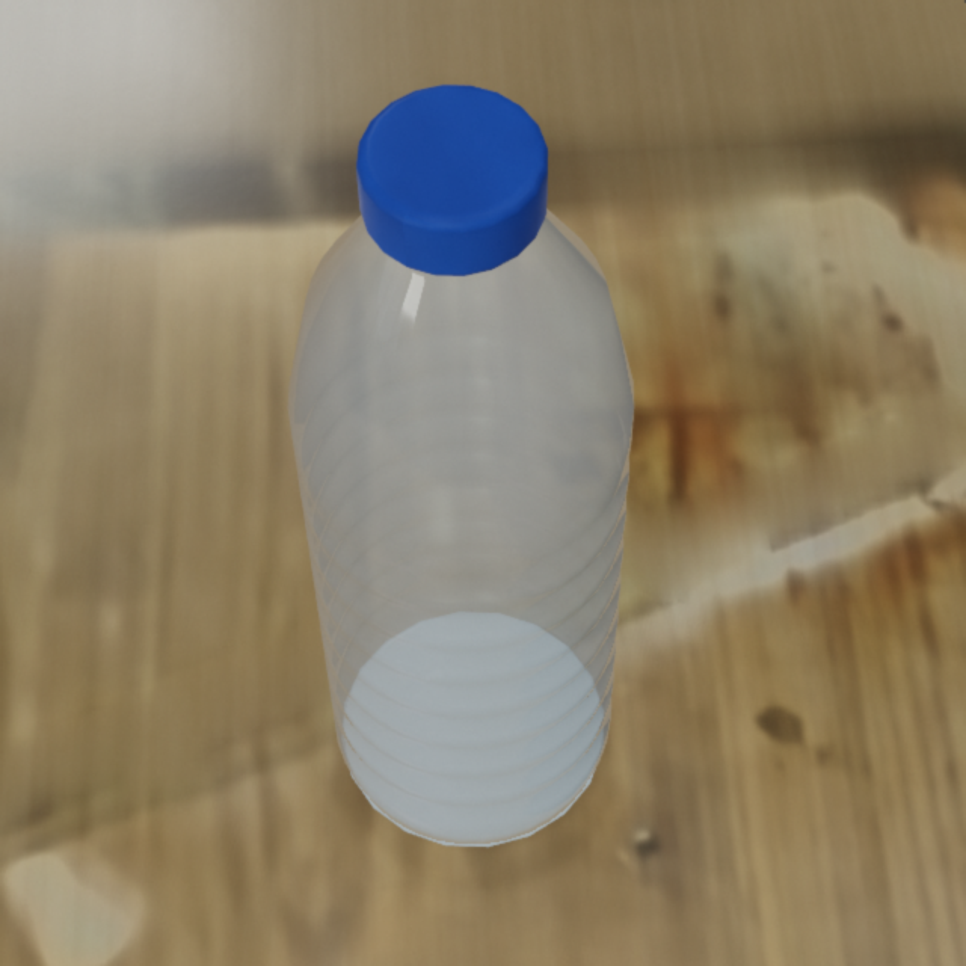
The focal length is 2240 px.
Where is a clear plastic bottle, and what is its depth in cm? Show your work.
Pixel: (430, 689)
Opposite edges: (306, 534), (624, 524)
Span in pixels = sqrt((624 - 306)^2 + (534 - 524)^2) = 318 px
True span: about 5.9 cm
Depth = focal length * true span / span in pixels = 2240 * 5.9 / 318 = 41.6 cm
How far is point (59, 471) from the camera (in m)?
0.556
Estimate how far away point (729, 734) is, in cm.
51.4
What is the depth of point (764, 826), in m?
0.501
